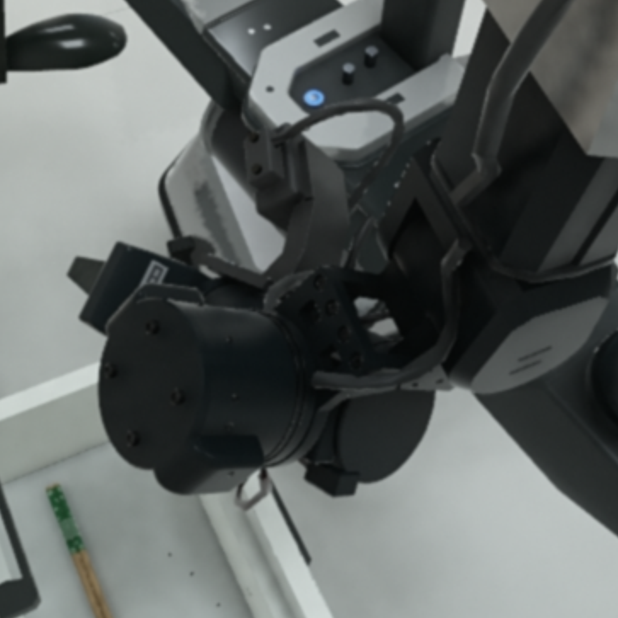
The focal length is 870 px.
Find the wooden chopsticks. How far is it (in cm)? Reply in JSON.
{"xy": [67, 533], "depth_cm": 78.4}
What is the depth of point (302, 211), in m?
0.38
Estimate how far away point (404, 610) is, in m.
1.16
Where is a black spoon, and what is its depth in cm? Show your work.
Position in the image: (91, 45)
Opposite edges: (64, 13), (68, 69)
Size in pixels = sqrt((68 - 64)^2 + (69 - 13)^2) = 56 px
Actual size ≈ 3.1 cm
Distance = focal length * actual size / size in pixels = 870 * 3.1 / 56 = 48.2 cm
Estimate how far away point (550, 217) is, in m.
0.23
